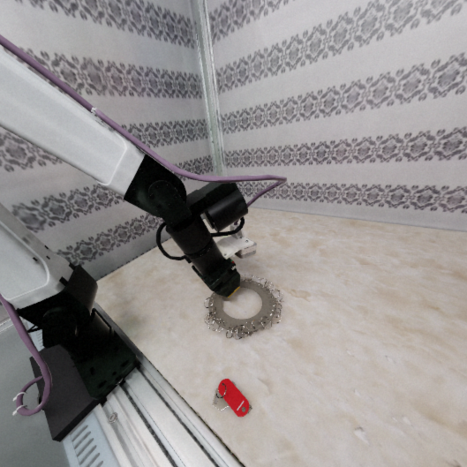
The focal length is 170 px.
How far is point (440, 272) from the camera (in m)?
0.371
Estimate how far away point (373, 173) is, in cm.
54.9
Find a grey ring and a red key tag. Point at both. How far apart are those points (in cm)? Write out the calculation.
Grey ring: pixel (259, 320), depth ~ 32.7 cm
Red key tag: pixel (224, 400), depth ~ 24.2 cm
Gap across the image ~ 10.5 cm
Depth gap = 32.7 - 24.2 = 8.5 cm
Straight-line distance = sqrt(gap across the image**2 + depth gap**2) = sqrt(10.5**2 + 8.5**2) = 13.5 cm
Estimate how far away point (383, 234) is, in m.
0.510
